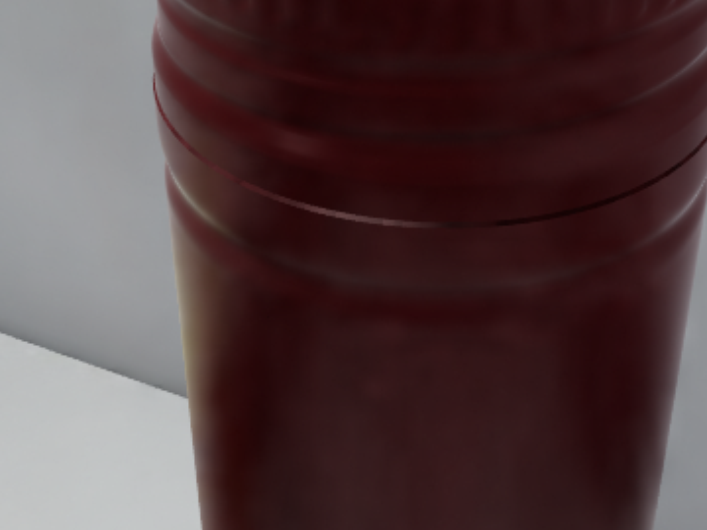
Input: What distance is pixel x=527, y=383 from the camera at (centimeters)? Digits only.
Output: 6.9
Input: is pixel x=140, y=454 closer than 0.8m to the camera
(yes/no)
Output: Yes
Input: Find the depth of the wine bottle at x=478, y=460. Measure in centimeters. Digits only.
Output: 7.2
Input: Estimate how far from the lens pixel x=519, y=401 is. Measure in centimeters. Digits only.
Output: 7.0
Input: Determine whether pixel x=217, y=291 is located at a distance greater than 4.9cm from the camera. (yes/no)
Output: Yes
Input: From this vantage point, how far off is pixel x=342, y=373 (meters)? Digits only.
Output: 0.069
